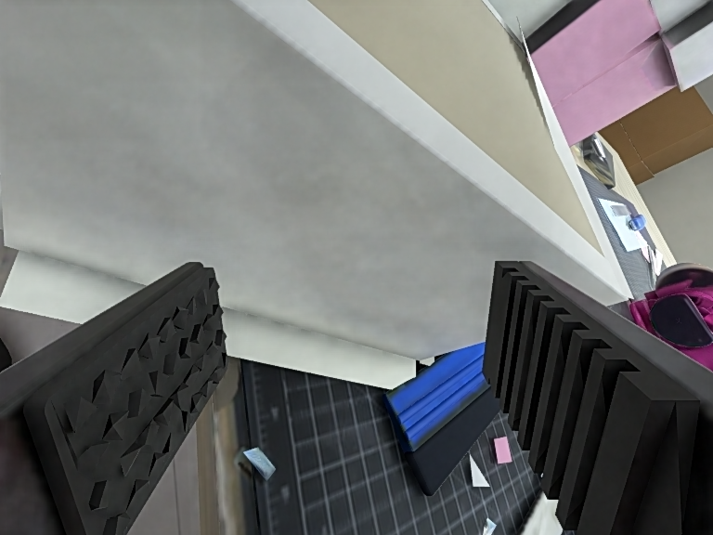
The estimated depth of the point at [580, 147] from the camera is 32.9 inches.
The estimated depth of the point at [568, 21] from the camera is 12.5 inches.
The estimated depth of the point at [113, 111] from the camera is 2.4 inches.
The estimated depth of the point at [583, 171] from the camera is 28.5 inches.
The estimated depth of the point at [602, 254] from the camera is 4.8 inches.
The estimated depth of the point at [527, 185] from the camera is 3.8 inches.
